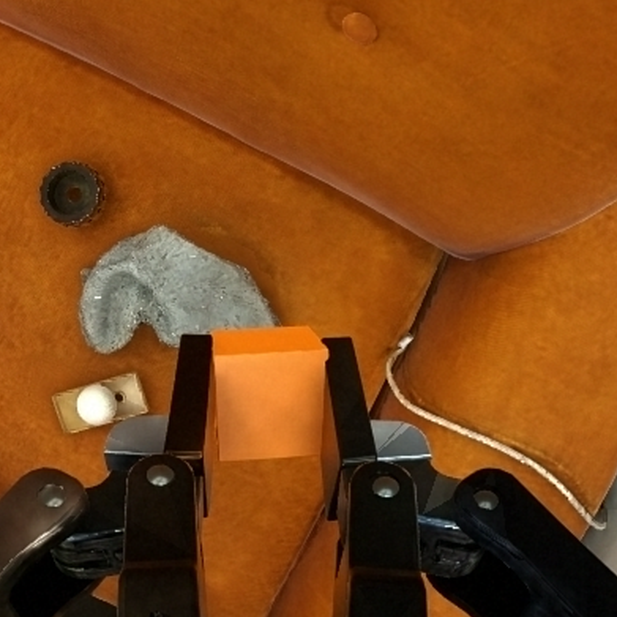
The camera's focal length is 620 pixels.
**Question:** Work out how far the small orange cube at (276,403) is from the black ring at (68,175).
(a) 475 mm (b) 270 mm
**Answer:** (a)

**Question:** Determine the distance from point (605,308) to point (581,261).
(a) 44 mm (b) 30 mm
**Answer:** (a)

**Question:** Depth estimate for the small orange cube at (276,403), please.
(a) 137 mm (b) 70 mm (c) 269 mm (d) 527 mm
**Answer:** (a)

**Question:** i need the depth for the black ring at (68,175)
(a) 839 mm (b) 537 mm
**Answer:** (b)

